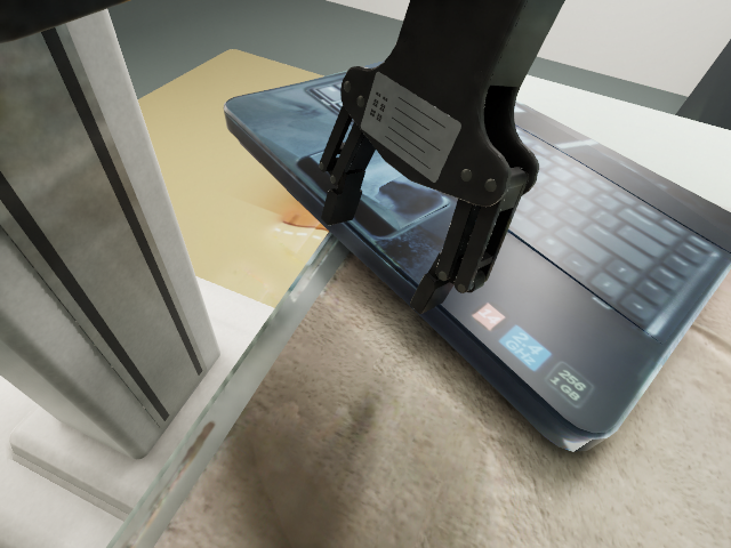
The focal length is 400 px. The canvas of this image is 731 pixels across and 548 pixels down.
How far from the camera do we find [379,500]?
0.565ft

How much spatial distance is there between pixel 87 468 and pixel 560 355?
2.050 feet

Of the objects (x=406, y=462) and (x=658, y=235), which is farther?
(x=658, y=235)

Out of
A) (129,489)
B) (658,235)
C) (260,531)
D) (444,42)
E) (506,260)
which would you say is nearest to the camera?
(444,42)

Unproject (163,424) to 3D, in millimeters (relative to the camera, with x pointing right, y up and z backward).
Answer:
(-285, -212, -570)

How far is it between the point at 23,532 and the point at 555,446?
26.79 inches

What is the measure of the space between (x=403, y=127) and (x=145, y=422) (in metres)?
0.542

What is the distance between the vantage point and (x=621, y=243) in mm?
260

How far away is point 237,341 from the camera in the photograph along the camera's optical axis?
2.263 feet

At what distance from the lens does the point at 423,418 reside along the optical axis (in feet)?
0.647

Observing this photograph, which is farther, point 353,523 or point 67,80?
point 67,80

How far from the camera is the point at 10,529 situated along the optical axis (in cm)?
52.8

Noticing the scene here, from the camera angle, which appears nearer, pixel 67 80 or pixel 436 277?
pixel 436 277

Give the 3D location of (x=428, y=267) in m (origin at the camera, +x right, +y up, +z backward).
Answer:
(0.036, 0.004, -0.231)

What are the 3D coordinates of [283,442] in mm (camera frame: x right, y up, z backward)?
(-37, -76, -183)

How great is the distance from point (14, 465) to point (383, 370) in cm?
65.8

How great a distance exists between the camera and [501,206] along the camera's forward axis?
146 millimetres

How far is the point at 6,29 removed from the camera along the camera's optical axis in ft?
0.404

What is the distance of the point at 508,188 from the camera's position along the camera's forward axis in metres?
0.143

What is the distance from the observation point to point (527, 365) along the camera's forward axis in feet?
0.640

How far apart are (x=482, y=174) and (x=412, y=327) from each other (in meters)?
0.113

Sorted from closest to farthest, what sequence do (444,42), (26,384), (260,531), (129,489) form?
(444,42)
(260,531)
(26,384)
(129,489)

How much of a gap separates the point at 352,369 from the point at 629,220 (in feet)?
0.713
